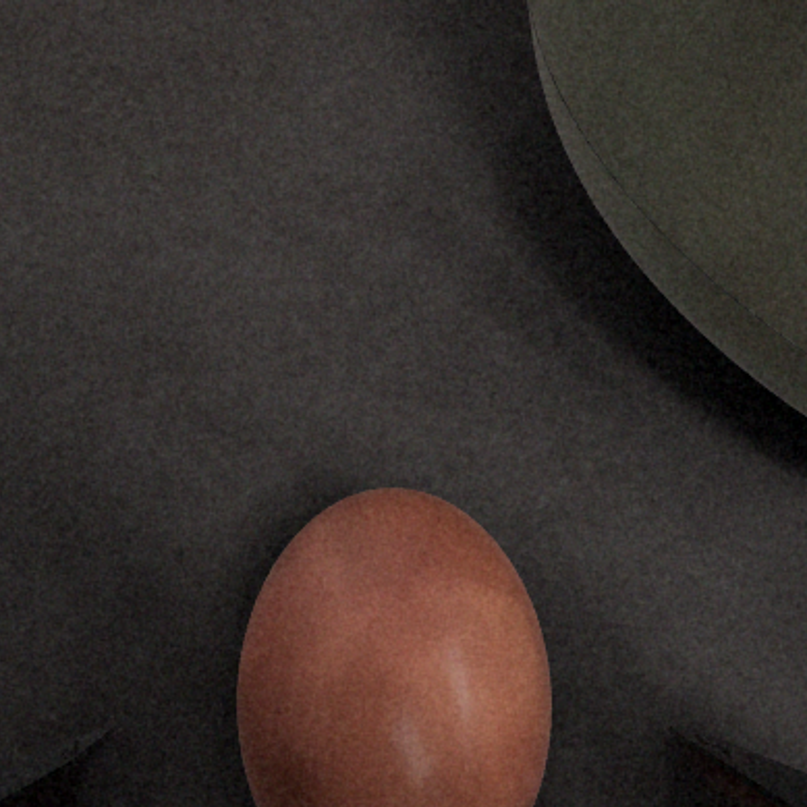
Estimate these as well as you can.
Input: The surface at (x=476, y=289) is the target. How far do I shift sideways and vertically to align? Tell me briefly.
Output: You'd go 1.7 cm right and 6.2 cm up.
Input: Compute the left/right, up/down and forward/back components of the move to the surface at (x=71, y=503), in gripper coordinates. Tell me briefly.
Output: Go 5.6 cm left, 2.5 cm up and 5.3 cm forward.
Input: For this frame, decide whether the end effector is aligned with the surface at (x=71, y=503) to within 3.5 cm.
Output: no
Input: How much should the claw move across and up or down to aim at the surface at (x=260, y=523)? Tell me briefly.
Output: Move the gripper 2.3 cm left and 2.2 cm up.
